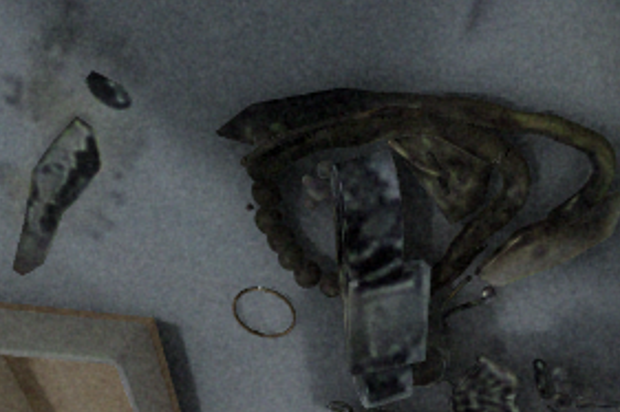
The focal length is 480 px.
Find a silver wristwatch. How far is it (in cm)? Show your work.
Position in the image: (380, 289)
Endpoints: (338, 282), (429, 273)
Span in the image = √((429 - 338)² + (282 - 273)²) = 91 px
Actual span ≈ 2.5 cm
Distance from the camera = focal length · actual span / span in the image = 480 · 2.5 / 91 = 13.2 cm
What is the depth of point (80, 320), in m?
0.176
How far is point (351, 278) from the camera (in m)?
0.127
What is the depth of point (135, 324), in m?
0.174
